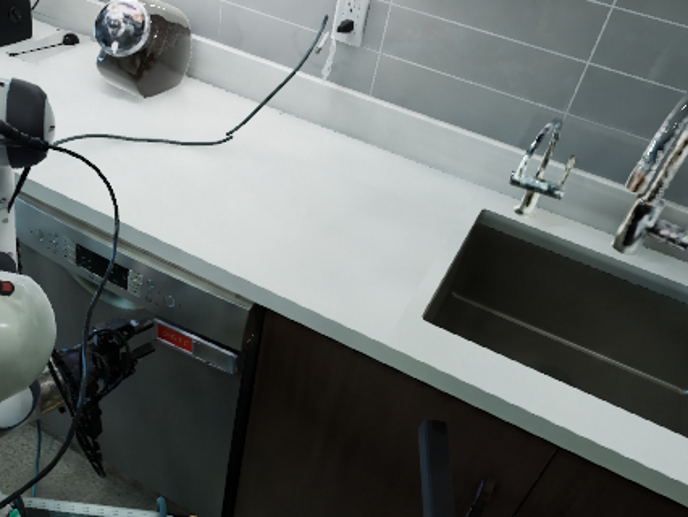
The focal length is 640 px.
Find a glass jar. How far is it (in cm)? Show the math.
Location: (159, 73)
Endpoints: (127, 91), (171, 5)
Size in pixels = √((171 - 127)² + (91 - 5)²) = 97 px
Actual size ≈ 21.6 cm
Distance = focal length × actual size / size in pixels = 640 × 21.6 / 97 = 142.5 cm
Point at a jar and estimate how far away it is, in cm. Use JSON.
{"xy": [133, 26], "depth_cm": 137.3}
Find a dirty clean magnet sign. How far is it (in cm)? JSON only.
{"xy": [160, 330], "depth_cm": 116.5}
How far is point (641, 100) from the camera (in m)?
1.184
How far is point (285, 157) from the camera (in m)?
1.359
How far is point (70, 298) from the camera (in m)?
1.249
